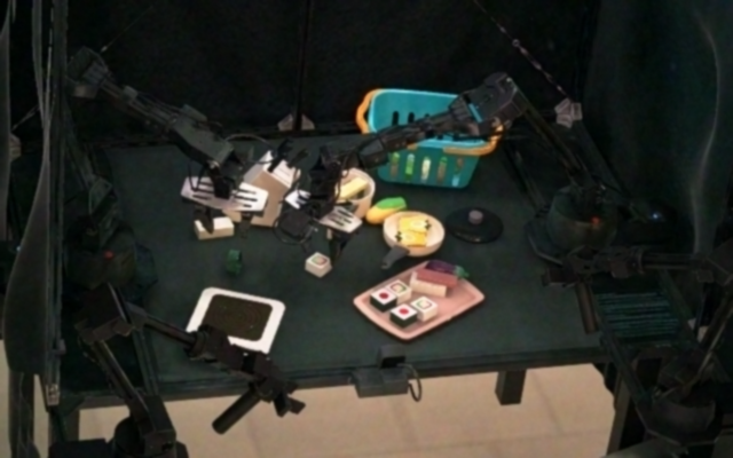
Estimate the distance between the camera and the point at column 322, row 47.
Options: 2.7 m | 4.4 m
=> 4.4 m
does the white sushi slice seen at column 396, row 285 exceed 2.5 m in distance from the camera
Options: Yes | No
=> Yes
What's the depth of the lid seen at column 464, row 219 in this frame?
Options: 6.2 m | 4.3 m
=> 4.3 m
What distance is the point at column 182, row 172 from the camera at?
Options: 2.1 m | 8.9 m | 4.3 m | 1.0 m
=> 4.3 m
